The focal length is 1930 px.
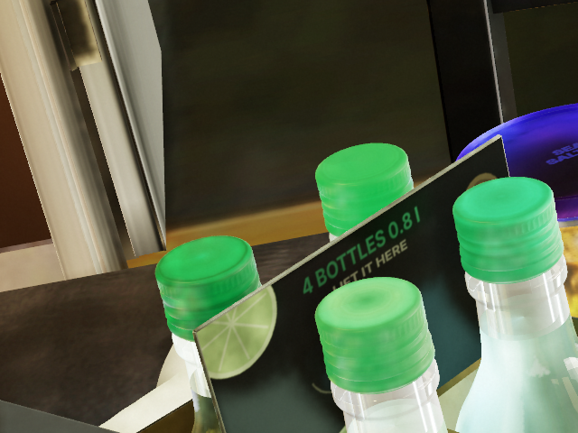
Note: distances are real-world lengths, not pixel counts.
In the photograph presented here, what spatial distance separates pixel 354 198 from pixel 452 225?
0.086 ft

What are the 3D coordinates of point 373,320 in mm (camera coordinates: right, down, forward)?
(19, 23, 432)

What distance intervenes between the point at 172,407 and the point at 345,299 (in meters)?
0.302

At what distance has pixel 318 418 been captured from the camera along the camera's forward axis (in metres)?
0.478

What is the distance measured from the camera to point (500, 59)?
1250 mm

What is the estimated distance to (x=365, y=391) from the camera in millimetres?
437

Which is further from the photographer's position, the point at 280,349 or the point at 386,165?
the point at 386,165

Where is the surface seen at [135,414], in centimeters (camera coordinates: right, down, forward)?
(-5.9, 7.6, 73.7)

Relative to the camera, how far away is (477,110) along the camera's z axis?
1.249 m

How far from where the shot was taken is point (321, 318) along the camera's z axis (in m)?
0.438

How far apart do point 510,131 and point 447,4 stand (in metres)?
0.496

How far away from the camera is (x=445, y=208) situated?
0.495m

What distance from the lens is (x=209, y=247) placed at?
1.581 feet

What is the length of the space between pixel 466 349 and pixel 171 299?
0.281ft

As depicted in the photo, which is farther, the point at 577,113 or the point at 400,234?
the point at 577,113

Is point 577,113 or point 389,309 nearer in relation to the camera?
point 389,309

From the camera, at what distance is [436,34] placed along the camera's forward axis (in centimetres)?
124.0

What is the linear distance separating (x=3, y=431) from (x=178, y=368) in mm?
517

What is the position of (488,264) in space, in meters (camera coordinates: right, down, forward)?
(0.048, 0.012, 0.468)

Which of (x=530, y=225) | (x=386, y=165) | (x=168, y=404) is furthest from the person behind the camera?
(x=168, y=404)

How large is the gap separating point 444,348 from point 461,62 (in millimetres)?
752

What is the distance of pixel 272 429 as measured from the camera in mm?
468

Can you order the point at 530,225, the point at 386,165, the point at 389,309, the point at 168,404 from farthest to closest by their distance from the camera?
the point at 168,404
the point at 386,165
the point at 530,225
the point at 389,309
